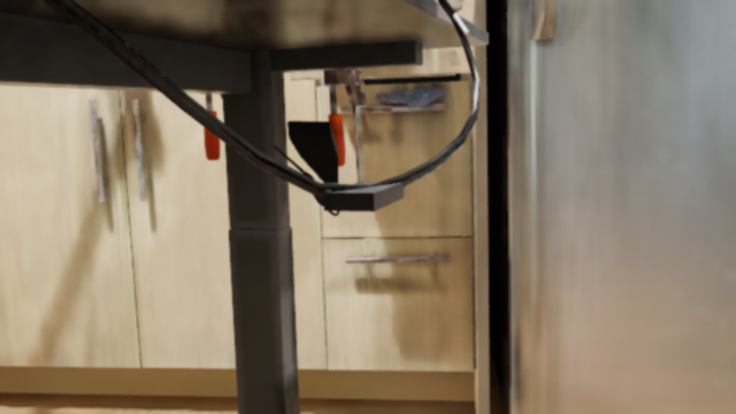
The drawer at 423,316 is roughly 0.30 m across.
The camera's distance to the drawer at 423,316 comes out to 1.36 m.
The camera is separated from the blue crumpled plastic bag at 415,100 by 1.26 m.
